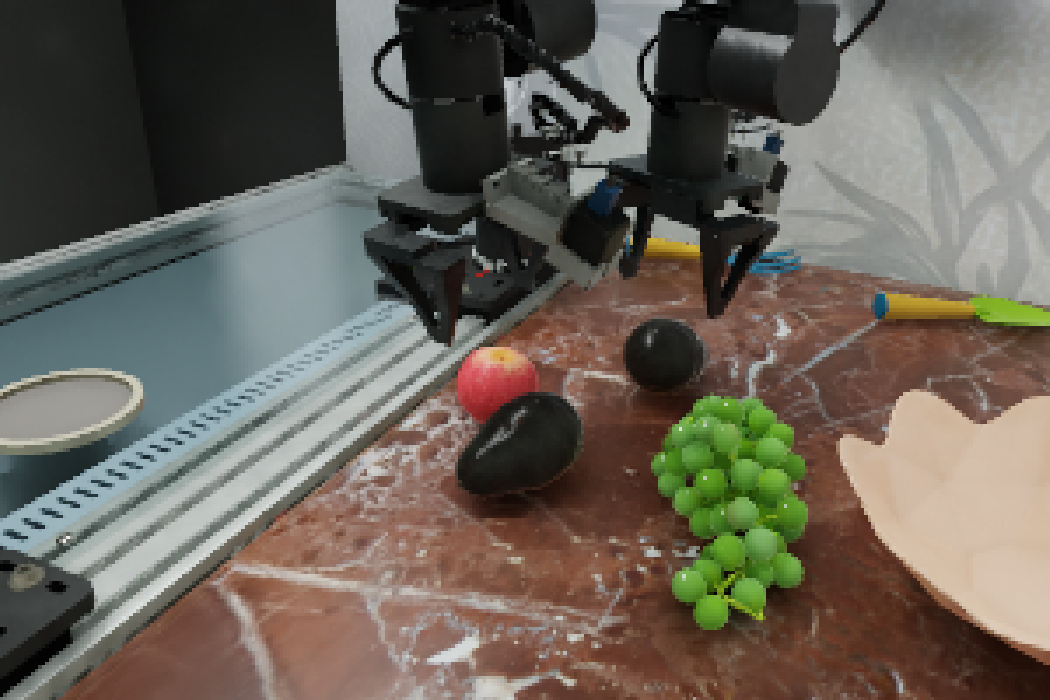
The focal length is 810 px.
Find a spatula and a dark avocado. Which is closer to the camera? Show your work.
Spatula: at (911, 309), depth ≈ 82.3 cm
Dark avocado: at (526, 428), depth ≈ 50.0 cm
Compare the depths: 50.0 < 82.3
Answer: dark avocado
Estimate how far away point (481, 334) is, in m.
0.728
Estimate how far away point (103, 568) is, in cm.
44.4
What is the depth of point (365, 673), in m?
0.390
